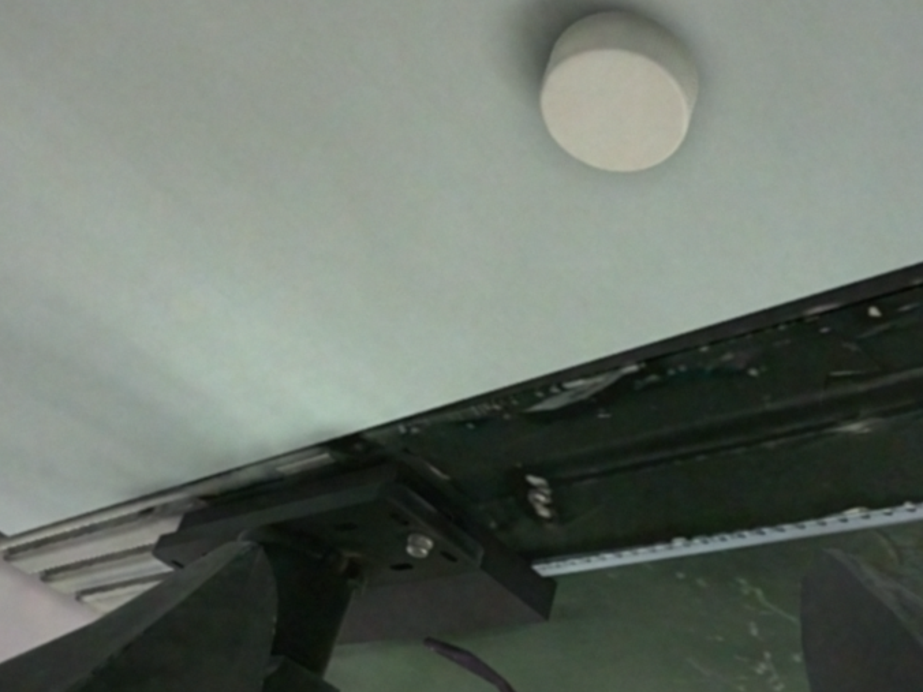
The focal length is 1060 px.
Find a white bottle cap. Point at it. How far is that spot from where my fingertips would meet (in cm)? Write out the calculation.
Where the fingertips would meet: pixel (534, 545), depth ≈ 14.3 cm
White bottle cap: pixel (612, 82), depth ≈ 28.6 cm
Ahead = object depth - fingertip depth = 28.6 - 14.3 = 14.3 cm
Right of the fingertips ≈ 1.8 cm
Down from the fingertips ≈ -10.8 cm
Distance = √(ahead² + right² + down²) = √(14.3² + 1.8² + (-10.8)²) = 18.0 cm
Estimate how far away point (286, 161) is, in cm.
36.1
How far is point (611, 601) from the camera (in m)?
0.579
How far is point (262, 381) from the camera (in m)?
0.477
